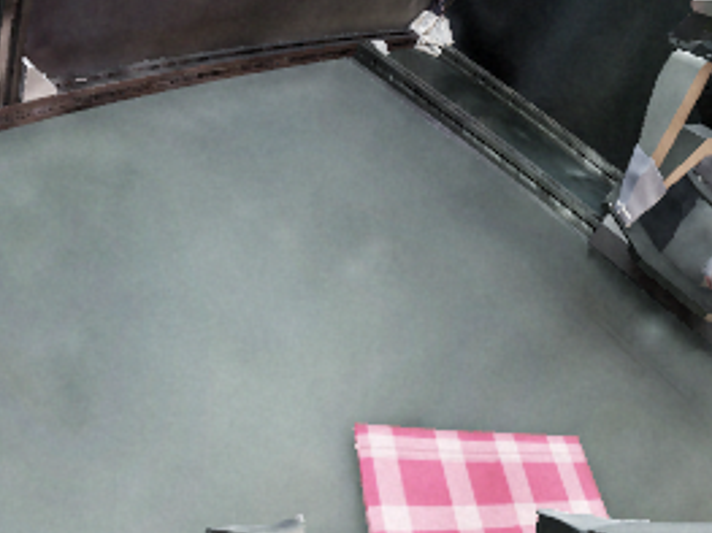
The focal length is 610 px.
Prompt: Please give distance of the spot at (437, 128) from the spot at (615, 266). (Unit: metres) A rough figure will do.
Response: 0.23

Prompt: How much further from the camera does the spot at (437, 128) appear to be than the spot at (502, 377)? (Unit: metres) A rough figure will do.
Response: 0.23

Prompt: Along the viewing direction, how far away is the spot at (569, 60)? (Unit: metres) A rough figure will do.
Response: 0.73

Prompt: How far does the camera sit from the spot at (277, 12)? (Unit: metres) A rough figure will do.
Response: 0.54

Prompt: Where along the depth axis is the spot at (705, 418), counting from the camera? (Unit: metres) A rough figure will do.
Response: 0.44

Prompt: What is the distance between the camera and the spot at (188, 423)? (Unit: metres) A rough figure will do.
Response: 0.28

